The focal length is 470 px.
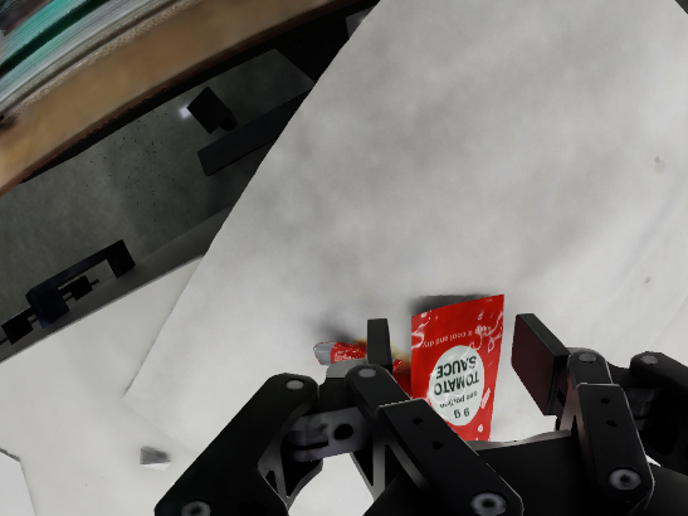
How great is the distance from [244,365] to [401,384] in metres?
0.06

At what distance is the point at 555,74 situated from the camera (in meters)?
0.15

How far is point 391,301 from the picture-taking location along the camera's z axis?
0.17m

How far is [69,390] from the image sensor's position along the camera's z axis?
0.20 m

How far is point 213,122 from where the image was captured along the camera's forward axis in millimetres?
900

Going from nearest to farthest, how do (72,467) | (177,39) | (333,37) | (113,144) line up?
(72,467) < (177,39) < (333,37) < (113,144)

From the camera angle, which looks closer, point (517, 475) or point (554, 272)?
point (517, 475)

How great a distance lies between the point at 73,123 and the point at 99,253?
16.0 cm

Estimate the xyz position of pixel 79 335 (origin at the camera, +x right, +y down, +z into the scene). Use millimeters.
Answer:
(-120, 36, 187)

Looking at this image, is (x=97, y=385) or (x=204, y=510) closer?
(x=204, y=510)

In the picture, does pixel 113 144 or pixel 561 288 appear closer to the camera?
pixel 561 288

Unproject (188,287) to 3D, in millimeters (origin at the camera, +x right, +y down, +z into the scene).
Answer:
(-61, 12, 176)

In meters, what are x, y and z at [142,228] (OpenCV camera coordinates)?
(-0.495, -0.067, 1.069)

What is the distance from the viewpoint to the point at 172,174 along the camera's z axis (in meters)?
1.03

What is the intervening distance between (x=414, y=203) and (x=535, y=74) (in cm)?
6.5

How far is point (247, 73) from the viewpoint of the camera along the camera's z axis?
96.2 cm

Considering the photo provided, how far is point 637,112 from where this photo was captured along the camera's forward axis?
0.486 feet

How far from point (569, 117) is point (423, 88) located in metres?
0.06

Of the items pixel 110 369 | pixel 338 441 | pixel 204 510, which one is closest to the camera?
pixel 204 510

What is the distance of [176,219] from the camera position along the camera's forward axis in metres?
1.06

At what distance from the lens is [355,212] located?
16.5 centimetres

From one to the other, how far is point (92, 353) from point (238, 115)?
0.89m

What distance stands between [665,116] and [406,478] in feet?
0.54
